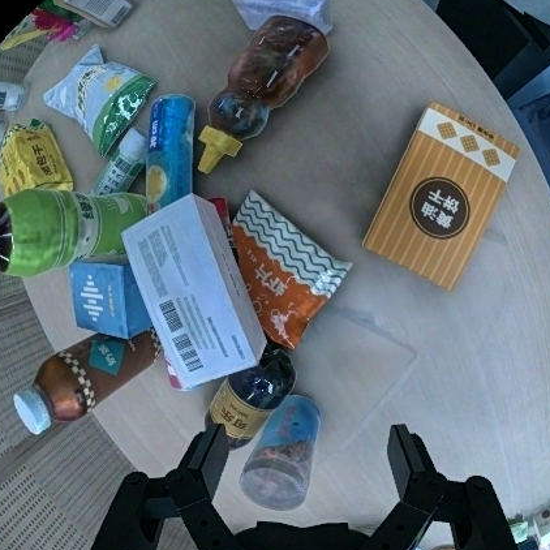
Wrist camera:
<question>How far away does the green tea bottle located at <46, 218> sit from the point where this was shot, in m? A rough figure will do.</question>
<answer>I'd say 0.16m.</answer>
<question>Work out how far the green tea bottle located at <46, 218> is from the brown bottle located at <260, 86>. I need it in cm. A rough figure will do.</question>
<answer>Around 18cm, point to point.</answer>
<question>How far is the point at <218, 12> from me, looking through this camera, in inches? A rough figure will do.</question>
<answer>The depth is 10in.</answer>
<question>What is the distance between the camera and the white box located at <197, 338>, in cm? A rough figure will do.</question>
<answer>I'd estimate 20cm.</answer>
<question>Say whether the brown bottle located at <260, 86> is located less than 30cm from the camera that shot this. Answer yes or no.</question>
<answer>yes</answer>
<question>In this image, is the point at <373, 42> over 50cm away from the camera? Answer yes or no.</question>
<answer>no</answer>
